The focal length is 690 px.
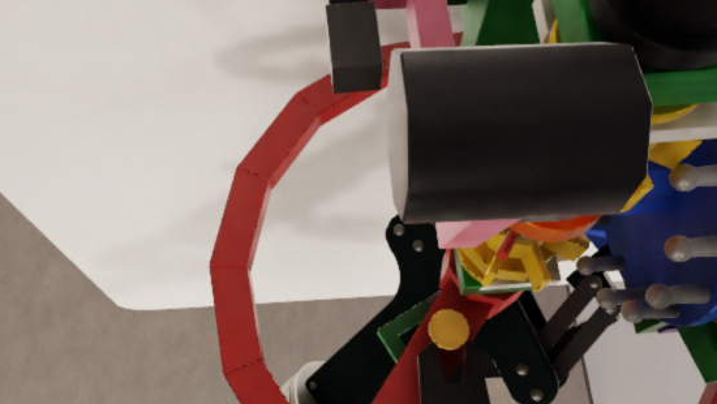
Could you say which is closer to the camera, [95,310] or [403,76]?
[403,76]

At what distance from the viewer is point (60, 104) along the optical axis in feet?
0.975

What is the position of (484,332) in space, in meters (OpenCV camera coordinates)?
(0.048, 0.050, 0.261)

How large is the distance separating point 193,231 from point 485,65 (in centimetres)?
41.3

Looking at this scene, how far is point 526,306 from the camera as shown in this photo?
0.274 m

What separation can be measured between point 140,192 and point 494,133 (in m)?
0.355

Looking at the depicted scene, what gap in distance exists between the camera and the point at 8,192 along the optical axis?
37.7cm

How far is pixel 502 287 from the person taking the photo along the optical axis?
193 mm

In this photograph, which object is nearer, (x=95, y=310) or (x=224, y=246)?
(x=224, y=246)

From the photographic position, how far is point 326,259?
21.64 inches

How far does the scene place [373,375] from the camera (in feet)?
0.930

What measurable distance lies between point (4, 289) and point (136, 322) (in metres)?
0.215

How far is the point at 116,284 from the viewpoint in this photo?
0.565 metres

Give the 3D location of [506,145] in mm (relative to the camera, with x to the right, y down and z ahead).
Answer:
(14, -5, 66)

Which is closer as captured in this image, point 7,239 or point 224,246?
point 224,246

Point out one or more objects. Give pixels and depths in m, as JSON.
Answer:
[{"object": "flywheel", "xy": [237, 232], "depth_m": 0.222}]

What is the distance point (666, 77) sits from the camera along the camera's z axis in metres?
0.094

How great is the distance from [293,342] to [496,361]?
32.38 inches
